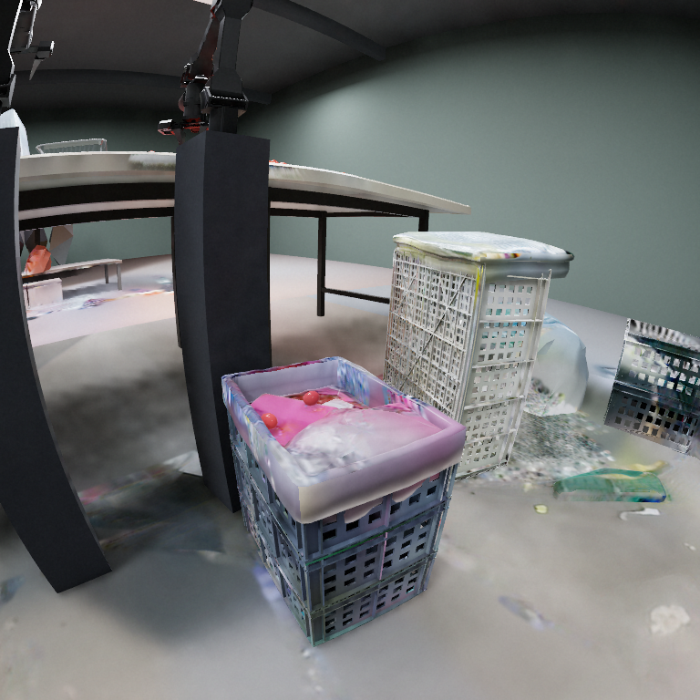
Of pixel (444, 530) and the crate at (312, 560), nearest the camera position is the crate at (312, 560).
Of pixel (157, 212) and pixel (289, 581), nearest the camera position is pixel (289, 581).
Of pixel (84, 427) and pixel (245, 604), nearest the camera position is pixel (245, 604).
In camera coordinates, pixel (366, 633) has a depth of 0.50 meters.
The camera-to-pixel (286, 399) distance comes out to 0.61 meters.
